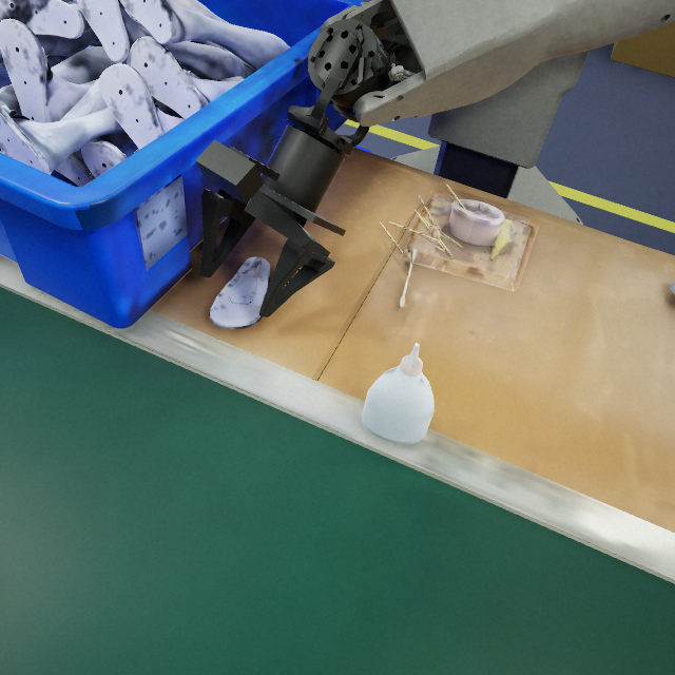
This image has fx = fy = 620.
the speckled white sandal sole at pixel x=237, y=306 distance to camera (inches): 22.6
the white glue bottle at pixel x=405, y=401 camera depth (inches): 18.0
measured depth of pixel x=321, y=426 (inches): 20.0
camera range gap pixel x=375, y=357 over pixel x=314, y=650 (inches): 6.3
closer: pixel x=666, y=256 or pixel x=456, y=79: pixel x=456, y=79
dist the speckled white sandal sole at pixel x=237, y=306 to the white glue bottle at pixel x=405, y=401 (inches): 7.9
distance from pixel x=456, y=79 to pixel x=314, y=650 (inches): 17.4
